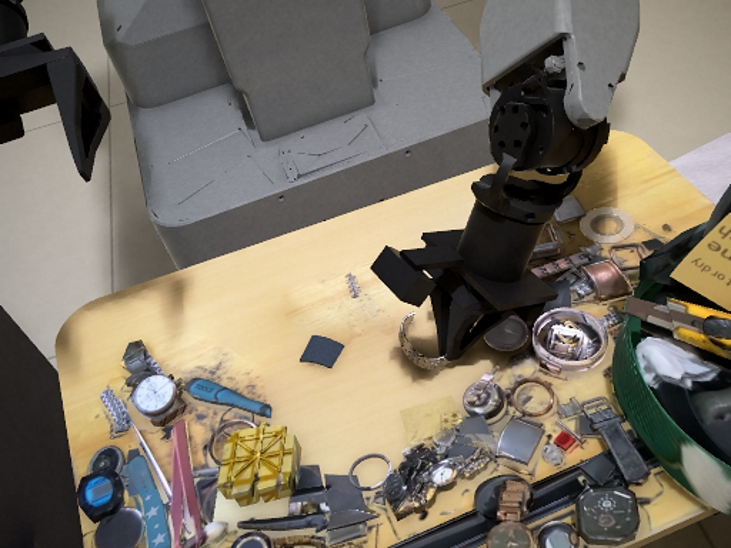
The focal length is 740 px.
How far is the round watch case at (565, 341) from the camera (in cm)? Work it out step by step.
Real size ≈ 6.3 cm
Edge pixels: (532, 341), (607, 341)
Size in pixels = 607 - 532 = 75 px
Depth = focal length * real size / size in pixels = 740 * 6.3 / 75 = 62.2 cm
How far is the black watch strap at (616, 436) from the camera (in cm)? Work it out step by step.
Real size ≈ 8.0 cm
Edge pixels: (591, 398), (645, 479)
Size in pixels = sqrt((645 - 591)^2 + (479 - 398)^2) = 97 px
Depth = focal length * real size / size in pixels = 740 * 8.0 / 97 = 61.0 cm
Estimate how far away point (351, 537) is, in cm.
57.5
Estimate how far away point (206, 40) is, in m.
1.05
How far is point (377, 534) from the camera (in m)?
0.58
